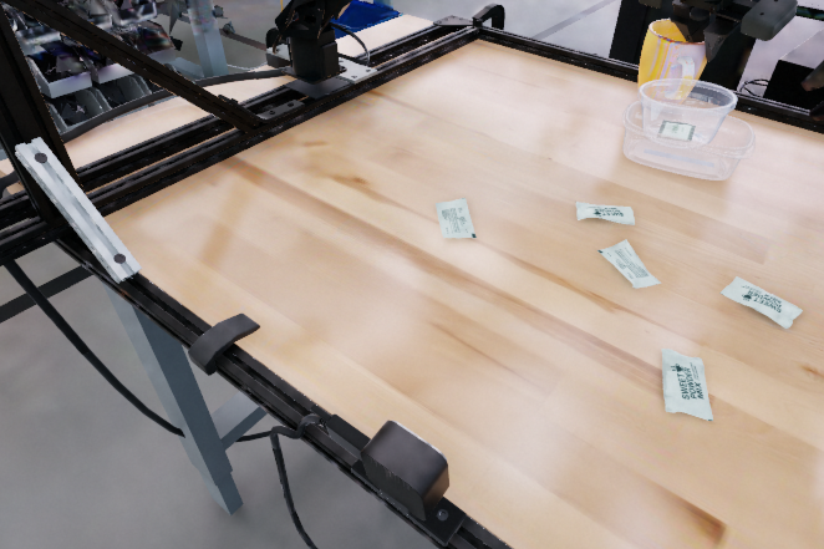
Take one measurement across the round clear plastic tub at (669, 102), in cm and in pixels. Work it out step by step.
Actual span ≈ 9.5 cm
Edges: (638, 99), (725, 116)
Apparent span = √((725 − 638)² + (116 − 99)²) = 89 px
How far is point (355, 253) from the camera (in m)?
0.525
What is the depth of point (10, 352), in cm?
145.5
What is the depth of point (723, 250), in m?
0.548
